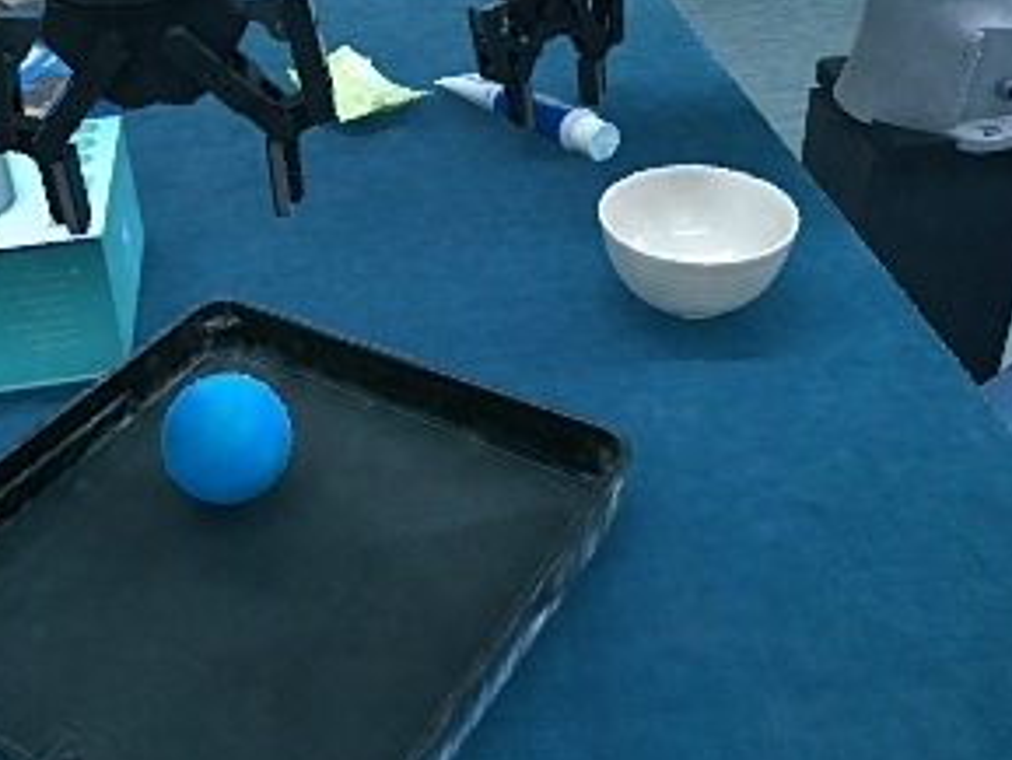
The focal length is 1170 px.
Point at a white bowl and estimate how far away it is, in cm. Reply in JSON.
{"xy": [723, 222], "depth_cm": 76.1}
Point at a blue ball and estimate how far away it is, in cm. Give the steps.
Position in the image: (208, 460)
Edge pixels: (161, 439), (289, 439)
Size in the image = 289 - 161 = 128 px
Actual size ≈ 6.2 cm
Depth = focal length * actual size / size in the image = 1170 * 6.2 / 128 = 56.7 cm
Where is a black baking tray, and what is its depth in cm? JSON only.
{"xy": [57, 639], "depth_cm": 52.9}
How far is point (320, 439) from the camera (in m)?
0.637
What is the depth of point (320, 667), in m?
0.508
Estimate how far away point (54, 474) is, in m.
0.616
